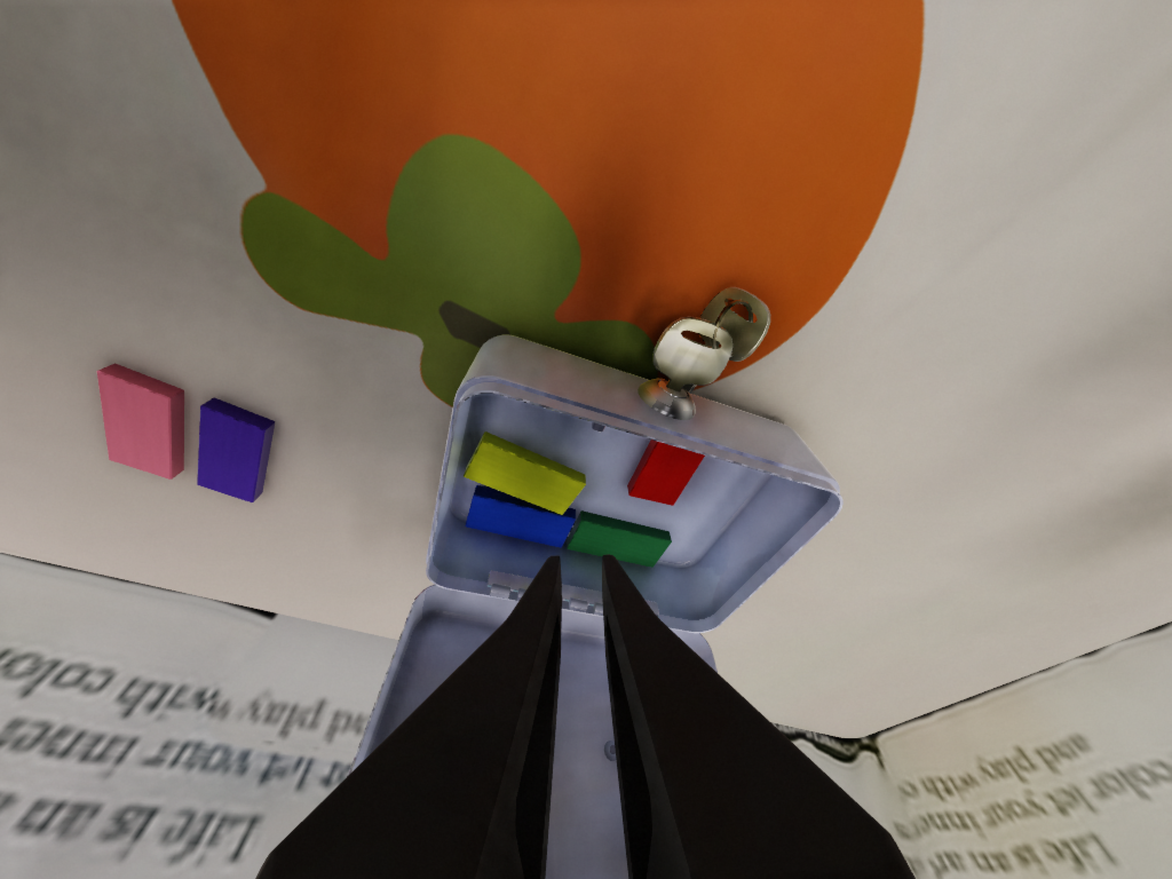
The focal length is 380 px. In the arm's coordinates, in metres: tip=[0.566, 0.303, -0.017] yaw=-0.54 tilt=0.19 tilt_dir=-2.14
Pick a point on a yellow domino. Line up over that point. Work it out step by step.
Yellow domino: at (496, 459)
Going straight down, the gripper lands at: (580, 455)
Offset right in the image: about -0.032 m
Offset up in the image: about 0.004 m
Image right, in the arm's axes = (cos(yaw), sin(yaw)) = (cos(-0.54), sin(-0.54)) = (0.858, -0.514)
Image up, in the arm's axes = (-sin(yaw), cos(yaw)) = (0.514, 0.858)
Move = offset right * image right + offset up * image up = -0.032 * (0.858, -0.514) + 0.004 * (0.514, 0.858) = (-0.025, 0.020) m
Target = tip + move = (0.566, 0.303) + (-0.025, 0.020) = (0.541, 0.323) m
Length of the move = sqrt((-0.025)^2 + 0.020^2) = 0.032 m
Lined up to begin with (within 0.02 m)? 0.032 >= 0.02, so no
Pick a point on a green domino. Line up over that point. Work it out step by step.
Green domino: at (627, 548)
Going straight down, the gripper lands at: (580, 455)
Offset right in the image: about 0.021 m
Offset up in the image: about -0.050 m
Image right, in the arm's axes = (cos(yaw), sin(yaw)) = (cos(-0.54), sin(-0.54)) = (0.858, -0.514)
Image up, in the arm's axes = (-sin(yaw), cos(yaw)) = (0.514, 0.858)
Move = offset right * image right + offset up * image up = 0.021 * (0.858, -0.514) + (-0.050) * (0.514, 0.858) = (-0.008, -0.054) m
Target = tip + move = (0.566, 0.303) + (-0.008, -0.054) = (0.558, 0.249) m
Length of the move = sqrt((-0.008)^2 + (-0.054)^2) = 0.055 m
Lined up to begin with (within 0.02 m)? 0.055 >= 0.02, so no
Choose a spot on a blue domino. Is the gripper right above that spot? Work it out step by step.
Blue domino: at (517, 520)
Going straight down, the gripper lands at: (580, 455)
Offset right in the image: about -0.028 m
Offset up in the image: about -0.029 m
Image right, in the arm's axes = (cos(yaw), sin(yaw)) = (cos(-0.54), sin(-0.54)) = (0.858, -0.514)
Image up, in the arm's axes = (-sin(yaw), cos(yaw)) = (0.514, 0.858)
Move = offset right * image right + offset up * image up = -0.028 * (0.858, -0.514) + (-0.029) * (0.514, 0.858) = (-0.039, -0.010) m
Target = tip + move = (0.566, 0.303) + (-0.039, -0.010) = (0.527, 0.293) m
Length of the move = sqrt((-0.039)^2 + (-0.010)^2) = 0.040 m
Lined up (within 0.02 m)? 0.040 >= 0.02, so no
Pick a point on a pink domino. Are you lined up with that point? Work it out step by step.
Pink domino: at (153, 434)
Going straight down, the gripper lands at: (580, 455)
Offset right in the image: about -0.159 m
Offset up in the image: about 0.014 m
Image right, in the arm's axes = (cos(yaw), sin(yaw)) = (cos(-0.54), sin(-0.54)) = (0.858, -0.514)
Image up, in the arm's axes = (-sin(yaw), cos(yaw)) = (0.514, 0.858)
Move = offset right * image right + offset up * image up = -0.159 * (0.858, -0.514) + 0.014 * (0.514, 0.858) = (-0.129, 0.094) m
Target = tip + move = (0.566, 0.303) + (-0.129, 0.094) = (0.437, 0.397) m
Length of the move = sqrt((-0.129)^2 + 0.094^2) = 0.160 m
Lined up (within 0.02 m)? 0.160 >= 0.02, so no
